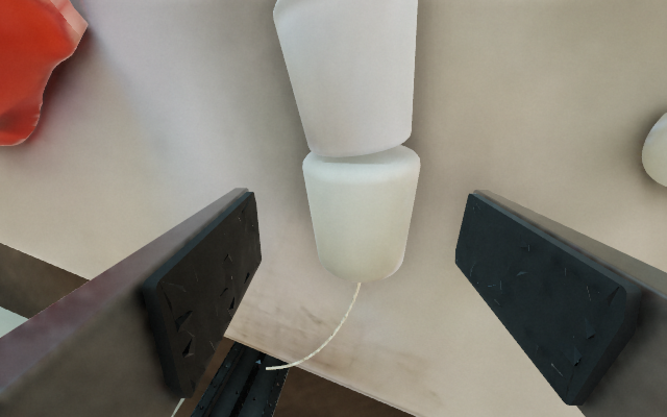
Input: In gripper terms, how much left/right and up/down until the tool tip points at the spot at (24,118)?
Output: 0.156 metres to the left; 0.031 metres up
Input: How far should the hand move laterally to line up with the spot at (15,41)?
Output: 0.122 metres to the left
Input: Could you work out the full three-part move from my fingertips to the spot at (8,0)?
Output: 0.117 metres to the left; 0.069 metres up; 0.030 metres forward
Input: How far up or down in the gripper frame must the TCP shift to be aligned with the spot at (15,41)?
Output: 0.058 metres up
Input: Give the along-axis distance from the fingertip plane to the spot at (24,118).
Output: 0.054 metres
Input: Determine if the end effector, advanced 0.02 metres along its pointing direction, would still be short of the spot at (15,41). Return a boolean.
Output: true
